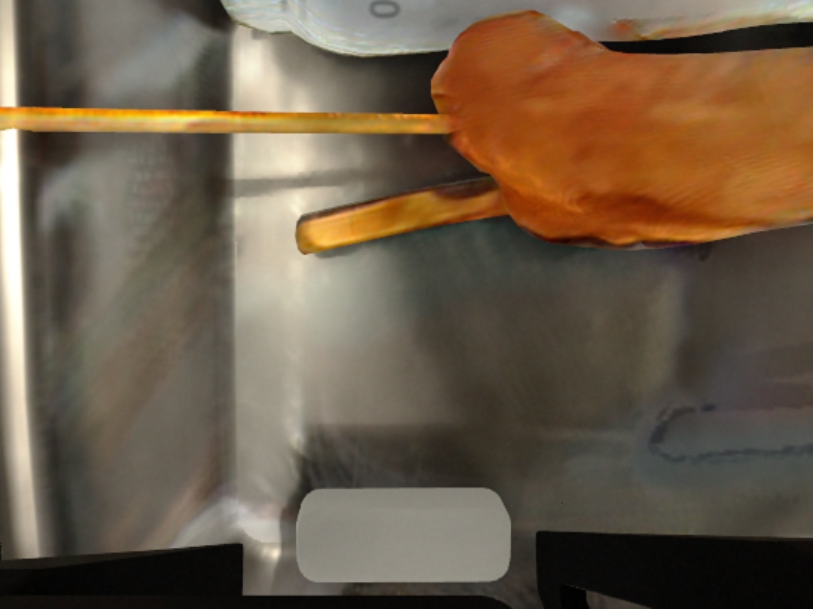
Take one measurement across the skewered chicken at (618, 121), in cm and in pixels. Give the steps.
True size ≈ 4.6 cm
Endpoints: (617, 51), (620, 250)
Size in the image = √((620 - 617)² + (250 - 51)²) = 199 px
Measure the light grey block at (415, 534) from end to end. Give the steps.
True size ≈ 5.7 cm
Endpoints: (296, 534), (510, 534)
Size in the image = 510 - 296 = 214 px
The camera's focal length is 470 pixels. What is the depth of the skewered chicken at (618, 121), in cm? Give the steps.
Depth = focal length × true size / size in the image = 470 × 4.6 / 199 = 10.9 cm
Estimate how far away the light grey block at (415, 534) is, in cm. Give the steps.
Depth = focal length × true size / size in the image = 470 × 5.7 / 214 = 12.5 cm
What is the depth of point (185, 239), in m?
0.116
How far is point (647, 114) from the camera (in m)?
0.104
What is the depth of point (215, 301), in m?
0.127
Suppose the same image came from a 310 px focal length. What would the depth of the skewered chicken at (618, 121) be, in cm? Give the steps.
Depth = focal length × true size / size in the image = 310 × 4.6 / 199 = 7.2 cm
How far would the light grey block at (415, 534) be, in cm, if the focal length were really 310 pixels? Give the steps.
Depth = focal length × true size / size in the image = 310 × 5.7 / 214 = 8.3 cm
